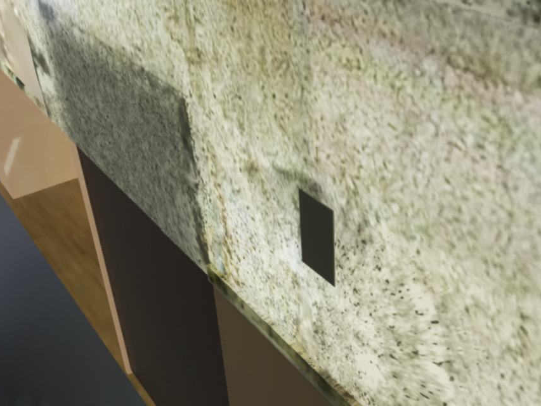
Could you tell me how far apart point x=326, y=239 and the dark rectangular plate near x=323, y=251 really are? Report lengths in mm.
23
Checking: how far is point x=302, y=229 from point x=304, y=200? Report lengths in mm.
51
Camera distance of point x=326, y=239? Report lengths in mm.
874
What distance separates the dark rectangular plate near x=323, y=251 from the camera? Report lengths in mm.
891
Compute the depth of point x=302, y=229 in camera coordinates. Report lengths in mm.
919
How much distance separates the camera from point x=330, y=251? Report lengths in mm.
877
